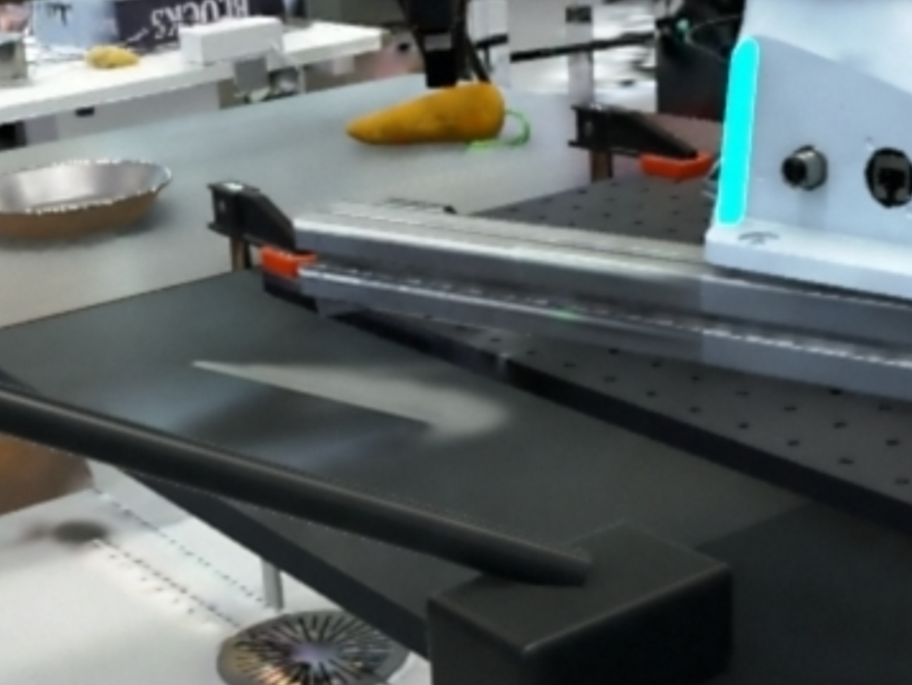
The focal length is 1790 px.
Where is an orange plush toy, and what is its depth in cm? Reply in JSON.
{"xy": [472, 110], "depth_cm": 125.8}
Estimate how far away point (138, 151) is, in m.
1.342
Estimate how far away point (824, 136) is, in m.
0.695
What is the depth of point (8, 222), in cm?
108.8
